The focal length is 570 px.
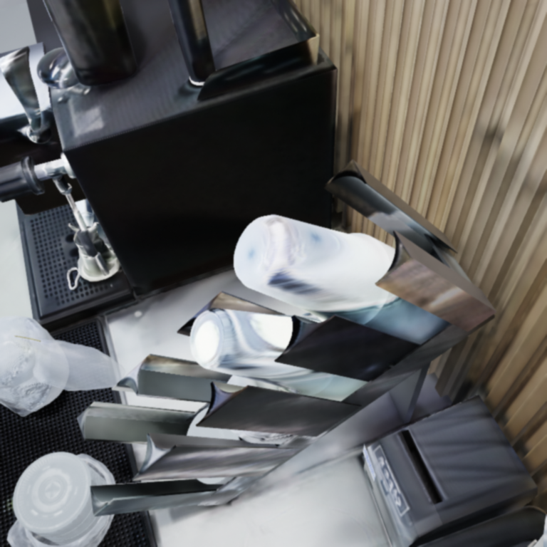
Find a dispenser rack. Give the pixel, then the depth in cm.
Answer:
(311, 347), 50.2 cm

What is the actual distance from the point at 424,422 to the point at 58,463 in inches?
18.14

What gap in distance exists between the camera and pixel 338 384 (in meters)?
0.611

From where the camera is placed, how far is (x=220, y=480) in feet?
2.350

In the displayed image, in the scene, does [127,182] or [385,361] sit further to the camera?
[127,182]

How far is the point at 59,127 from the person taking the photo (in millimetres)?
717

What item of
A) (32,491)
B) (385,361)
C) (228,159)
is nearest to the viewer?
(385,361)

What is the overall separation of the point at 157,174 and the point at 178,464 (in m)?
0.382

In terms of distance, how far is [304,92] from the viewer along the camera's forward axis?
29.75 inches

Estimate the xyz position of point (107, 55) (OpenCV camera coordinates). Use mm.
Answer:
(-212, -279, 728)

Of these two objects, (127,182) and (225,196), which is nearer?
(127,182)

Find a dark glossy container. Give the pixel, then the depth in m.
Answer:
(88,43), 0.710 m

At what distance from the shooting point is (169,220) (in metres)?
0.851

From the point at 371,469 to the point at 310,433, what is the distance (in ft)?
0.344

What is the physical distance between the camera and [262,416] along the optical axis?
57.7 cm

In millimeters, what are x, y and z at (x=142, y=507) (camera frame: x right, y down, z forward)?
(-149, 267, 651)

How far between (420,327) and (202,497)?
1.161 feet

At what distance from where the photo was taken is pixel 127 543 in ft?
2.473

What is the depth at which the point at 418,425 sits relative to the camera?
2.263 feet
